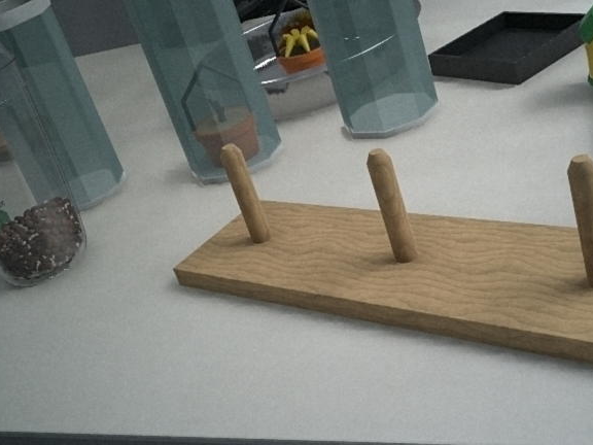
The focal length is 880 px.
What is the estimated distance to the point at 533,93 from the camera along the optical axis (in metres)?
0.701

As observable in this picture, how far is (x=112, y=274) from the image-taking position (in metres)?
0.650

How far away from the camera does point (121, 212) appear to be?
29.49 inches

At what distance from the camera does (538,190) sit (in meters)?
0.565

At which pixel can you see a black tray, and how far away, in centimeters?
(514, 43), 79.7 centimeters

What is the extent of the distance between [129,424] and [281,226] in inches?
7.12

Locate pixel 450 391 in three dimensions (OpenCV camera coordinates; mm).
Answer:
(74, 82, 422)

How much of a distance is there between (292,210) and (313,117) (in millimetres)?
211

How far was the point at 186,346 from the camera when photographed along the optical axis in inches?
20.91

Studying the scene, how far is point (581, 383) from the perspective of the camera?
15.74 inches

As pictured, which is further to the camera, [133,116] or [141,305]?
[133,116]

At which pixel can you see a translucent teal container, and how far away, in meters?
(400, 77), 0.692 meters

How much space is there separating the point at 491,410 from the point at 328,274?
151mm

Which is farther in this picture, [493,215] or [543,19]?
[543,19]

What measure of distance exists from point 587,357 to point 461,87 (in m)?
0.397

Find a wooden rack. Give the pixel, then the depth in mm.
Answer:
[446,281], 479 mm

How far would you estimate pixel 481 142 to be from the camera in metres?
0.652

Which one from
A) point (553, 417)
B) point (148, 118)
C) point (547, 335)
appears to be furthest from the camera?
point (148, 118)

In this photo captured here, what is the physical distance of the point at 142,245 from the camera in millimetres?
678

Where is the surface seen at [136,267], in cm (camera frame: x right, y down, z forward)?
(-11.8, 3.3, 64.8)
